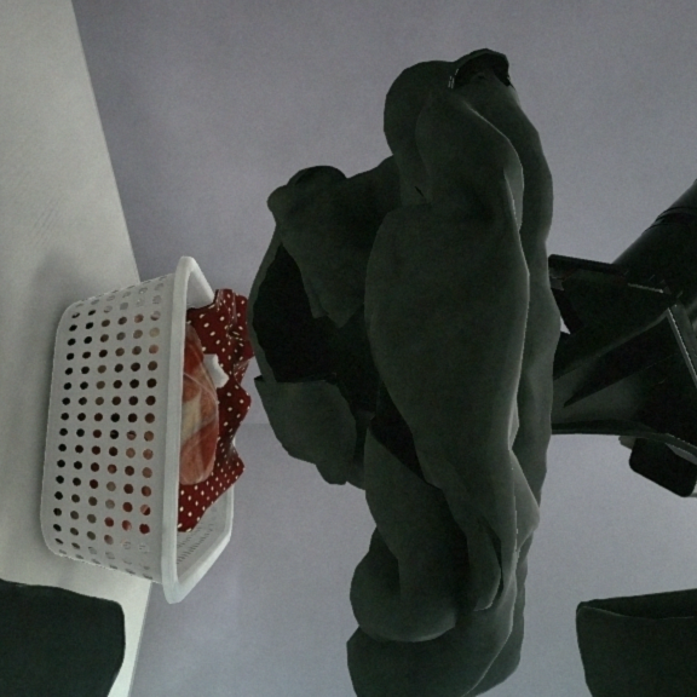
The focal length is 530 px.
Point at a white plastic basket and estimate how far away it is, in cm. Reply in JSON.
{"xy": [160, 547], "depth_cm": 37.0}
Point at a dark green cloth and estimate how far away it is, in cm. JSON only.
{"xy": [385, 392], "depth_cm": 14.3}
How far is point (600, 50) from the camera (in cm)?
55.1
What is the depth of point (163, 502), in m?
0.364
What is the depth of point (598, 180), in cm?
65.2
